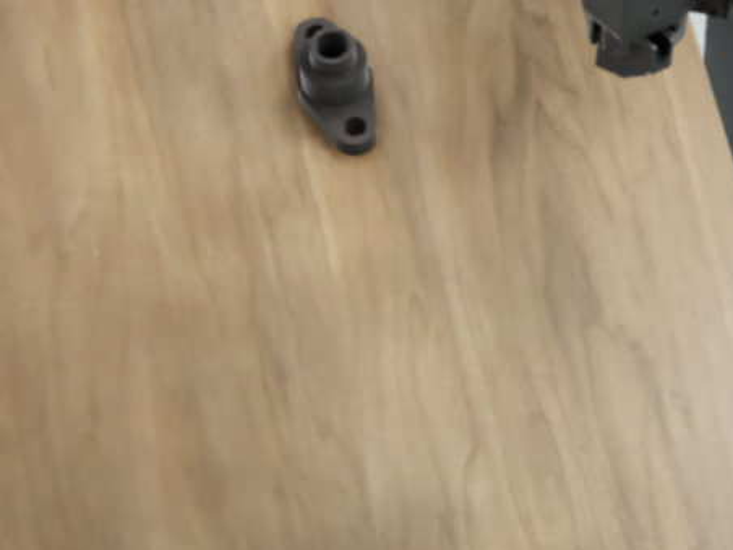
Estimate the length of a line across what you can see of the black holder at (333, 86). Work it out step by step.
Physical size ≈ 4.8 cm
Edges: (298, 90), (372, 83)
Size in pixels = √((372 − 298)² + (90 − 83)²) = 74 px
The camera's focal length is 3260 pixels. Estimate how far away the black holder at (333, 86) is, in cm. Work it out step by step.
Distance from the camera = focal length × physical size / size in pixels = 3260 × 4.8 / 74 = 211.5 cm
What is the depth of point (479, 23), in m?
2.161
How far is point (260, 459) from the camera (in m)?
1.982
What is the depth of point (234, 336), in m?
2.030
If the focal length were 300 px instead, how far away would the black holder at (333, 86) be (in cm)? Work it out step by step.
Distance from the camera = focal length × physical size / size in pixels = 300 × 4.8 / 74 = 19.5 cm
